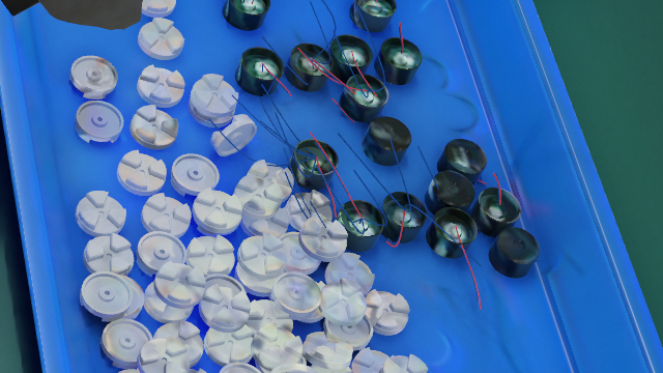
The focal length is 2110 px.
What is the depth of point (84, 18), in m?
0.490
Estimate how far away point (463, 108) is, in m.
0.945
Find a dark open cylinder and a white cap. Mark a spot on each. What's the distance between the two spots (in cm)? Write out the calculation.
Dark open cylinder: at (307, 148), depth ≈ 89.1 cm
White cap: at (267, 346), depth ≈ 81.7 cm
Offset in the image plane ≈ 7.9 cm
Depth offset = 89.1 − 81.7 = 7.4 cm
Total distance = √(offset in the image plane² + depth offset²) = √(7.9² + 7.4²) = 10.8 cm
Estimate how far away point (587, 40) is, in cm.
100.3
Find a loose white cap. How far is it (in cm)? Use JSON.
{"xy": [201, 170], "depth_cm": 87.0}
